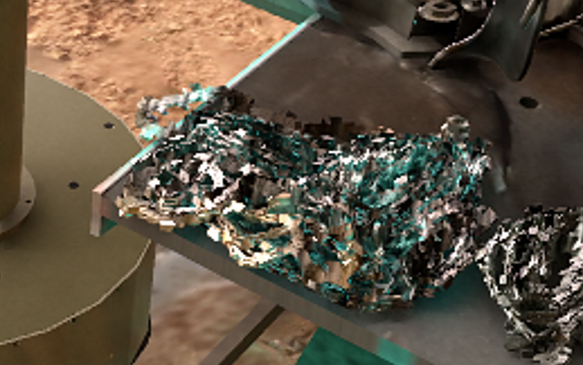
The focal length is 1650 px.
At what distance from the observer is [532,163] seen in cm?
106.9

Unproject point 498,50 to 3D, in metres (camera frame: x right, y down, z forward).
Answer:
(0.135, -0.086, 1.096)

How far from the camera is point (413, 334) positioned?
3.033 ft

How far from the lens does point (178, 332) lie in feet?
7.418

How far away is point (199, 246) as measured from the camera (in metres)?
0.961

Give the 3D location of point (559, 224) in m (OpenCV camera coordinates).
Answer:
(0.156, 0.024, 0.994)

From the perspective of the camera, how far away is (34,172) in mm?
1941

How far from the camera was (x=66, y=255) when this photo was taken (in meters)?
1.830

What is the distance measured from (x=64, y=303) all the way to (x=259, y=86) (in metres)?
0.731

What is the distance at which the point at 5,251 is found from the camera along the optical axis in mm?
1822

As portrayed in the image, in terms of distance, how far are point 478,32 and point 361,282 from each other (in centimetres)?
23.1

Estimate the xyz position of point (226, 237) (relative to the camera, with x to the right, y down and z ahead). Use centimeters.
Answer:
(-3.7, 3.2, 95.1)

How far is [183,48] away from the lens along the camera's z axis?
9.282 ft

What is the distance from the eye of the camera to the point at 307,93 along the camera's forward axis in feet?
3.607
